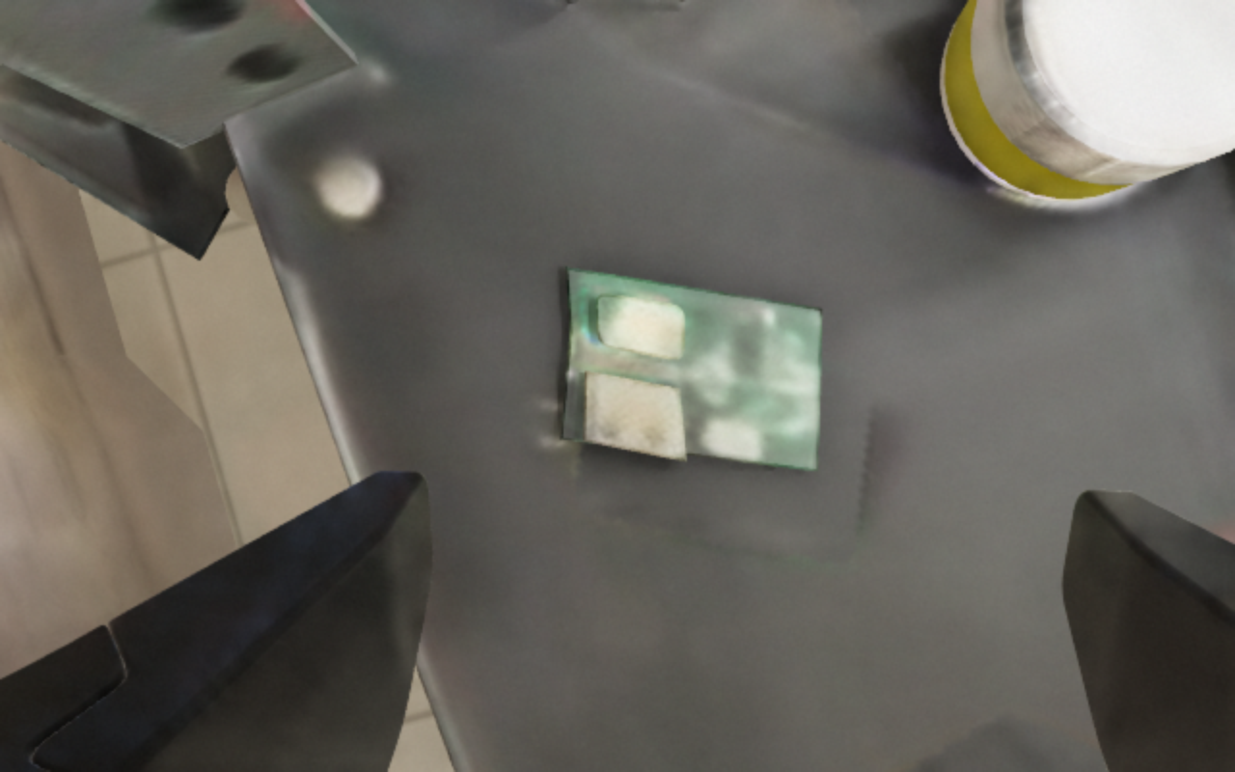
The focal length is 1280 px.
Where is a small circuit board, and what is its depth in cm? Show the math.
Position in the image: (749, 359)
Edges: (567, 354), (819, 395)
Size in the image = √((819 - 567)² + (395 - 354)²) = 255 px
Actual size ≈ 3.7 cm
Depth = focal length × actual size / size in the image = 1280 × 3.7 / 255 = 18.6 cm
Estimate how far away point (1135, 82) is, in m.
0.14
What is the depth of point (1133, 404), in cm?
18.5
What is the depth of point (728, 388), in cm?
18.5
